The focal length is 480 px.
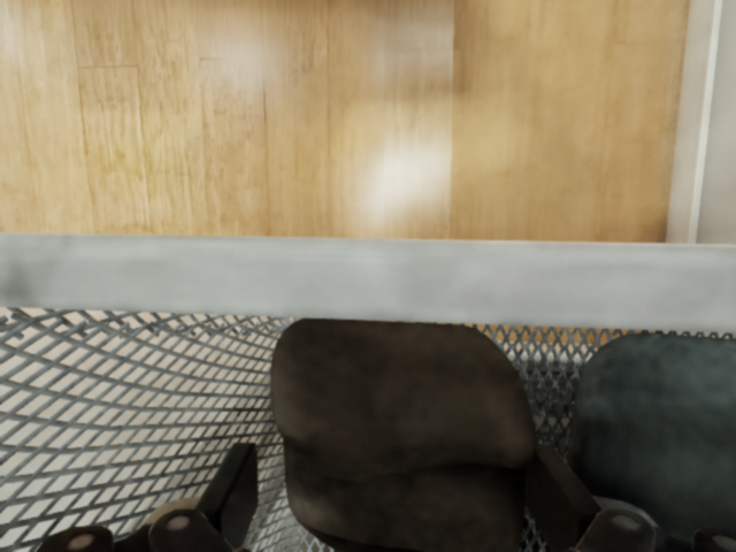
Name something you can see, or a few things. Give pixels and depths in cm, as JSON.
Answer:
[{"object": "mesh drawer", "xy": [457, 267], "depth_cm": 6.3}]

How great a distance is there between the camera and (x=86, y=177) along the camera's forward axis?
1.073 metres

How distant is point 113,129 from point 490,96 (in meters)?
0.805

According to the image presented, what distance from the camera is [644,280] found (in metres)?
0.061

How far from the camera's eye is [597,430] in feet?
0.456

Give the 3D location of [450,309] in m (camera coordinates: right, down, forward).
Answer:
(0.011, 0.005, 0.064)

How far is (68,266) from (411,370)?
4.02 inches

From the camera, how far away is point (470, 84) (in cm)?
95.4

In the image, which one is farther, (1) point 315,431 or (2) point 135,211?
(2) point 135,211

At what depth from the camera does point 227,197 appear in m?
1.046

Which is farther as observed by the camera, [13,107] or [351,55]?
[13,107]

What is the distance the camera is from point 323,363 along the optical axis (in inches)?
5.99

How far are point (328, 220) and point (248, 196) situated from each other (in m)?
0.181

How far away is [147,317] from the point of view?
2.677 feet

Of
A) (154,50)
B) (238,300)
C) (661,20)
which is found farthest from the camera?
(154,50)

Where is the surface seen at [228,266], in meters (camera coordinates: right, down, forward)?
(-0.019, -0.001, 0.067)

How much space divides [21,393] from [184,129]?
686 mm

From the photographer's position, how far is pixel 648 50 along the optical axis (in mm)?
909
